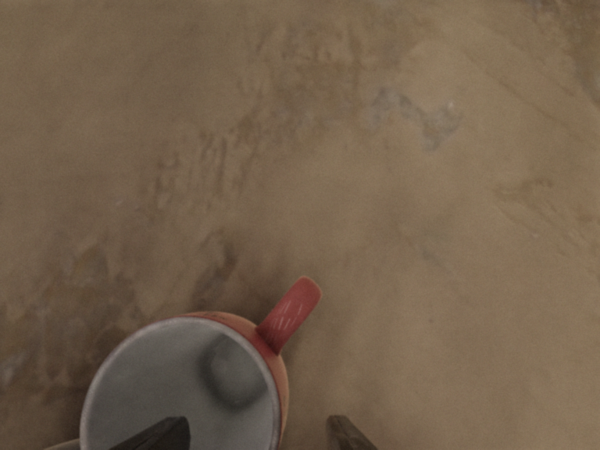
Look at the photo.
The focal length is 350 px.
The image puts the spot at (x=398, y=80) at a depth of 9.2 inches.
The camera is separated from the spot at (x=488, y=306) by 8.0 inches.
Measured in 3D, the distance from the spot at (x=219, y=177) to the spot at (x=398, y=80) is 5.3 inches.
